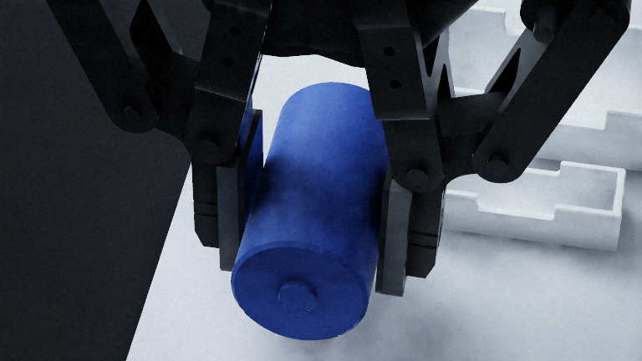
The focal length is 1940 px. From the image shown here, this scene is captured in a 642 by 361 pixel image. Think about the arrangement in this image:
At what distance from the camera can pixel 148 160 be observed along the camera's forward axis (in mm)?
547

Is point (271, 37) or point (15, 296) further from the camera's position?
point (15, 296)

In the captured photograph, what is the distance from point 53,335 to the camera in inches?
19.71

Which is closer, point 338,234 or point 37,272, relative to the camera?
point 338,234

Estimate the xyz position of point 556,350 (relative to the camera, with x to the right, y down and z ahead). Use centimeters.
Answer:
(5.9, 4.3, 49.0)

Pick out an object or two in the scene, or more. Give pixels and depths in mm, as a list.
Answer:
- thick blue cylinder [316, 231]: 446 mm

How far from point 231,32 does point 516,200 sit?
0.133 metres

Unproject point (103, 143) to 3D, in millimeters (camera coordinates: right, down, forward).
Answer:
(-62, -11, 552)

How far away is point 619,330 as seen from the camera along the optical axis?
0.495 metres

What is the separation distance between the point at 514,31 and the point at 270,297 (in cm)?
14.1

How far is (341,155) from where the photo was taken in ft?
1.530

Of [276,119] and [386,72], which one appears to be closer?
[386,72]

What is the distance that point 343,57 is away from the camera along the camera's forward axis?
0.427 meters

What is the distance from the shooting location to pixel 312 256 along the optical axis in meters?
0.444

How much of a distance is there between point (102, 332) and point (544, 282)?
0.116 metres

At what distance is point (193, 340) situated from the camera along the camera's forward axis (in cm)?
49.2

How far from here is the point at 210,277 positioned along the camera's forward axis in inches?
19.97

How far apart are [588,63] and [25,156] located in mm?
195
